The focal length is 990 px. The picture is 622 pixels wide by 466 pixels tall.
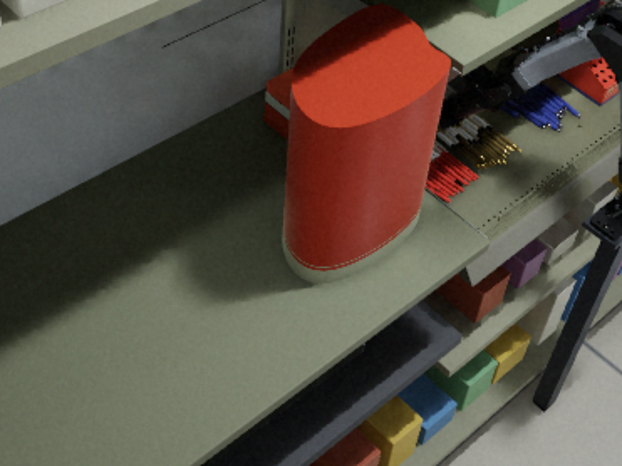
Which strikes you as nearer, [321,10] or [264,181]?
[264,181]

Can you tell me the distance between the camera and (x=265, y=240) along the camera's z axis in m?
1.738

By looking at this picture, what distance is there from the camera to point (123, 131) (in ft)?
5.888

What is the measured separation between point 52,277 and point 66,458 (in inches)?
13.13

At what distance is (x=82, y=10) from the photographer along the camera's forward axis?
1035mm

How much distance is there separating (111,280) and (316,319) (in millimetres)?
342

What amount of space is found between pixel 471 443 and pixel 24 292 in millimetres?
1276

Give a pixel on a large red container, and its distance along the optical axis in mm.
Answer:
(361,91), 1464 mm

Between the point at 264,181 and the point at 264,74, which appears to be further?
the point at 264,74

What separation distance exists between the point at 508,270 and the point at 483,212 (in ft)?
1.086

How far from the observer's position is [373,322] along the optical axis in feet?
5.365

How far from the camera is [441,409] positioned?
230.6 cm

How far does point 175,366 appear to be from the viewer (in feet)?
5.119

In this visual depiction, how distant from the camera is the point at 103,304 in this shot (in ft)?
5.348

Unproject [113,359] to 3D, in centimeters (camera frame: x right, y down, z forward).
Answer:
(-30.4, 19.5, 156.3)

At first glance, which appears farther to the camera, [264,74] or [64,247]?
[264,74]

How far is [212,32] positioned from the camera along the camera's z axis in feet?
5.885

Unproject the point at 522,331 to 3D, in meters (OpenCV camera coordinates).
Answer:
(0.525, 0.244, 2.437)
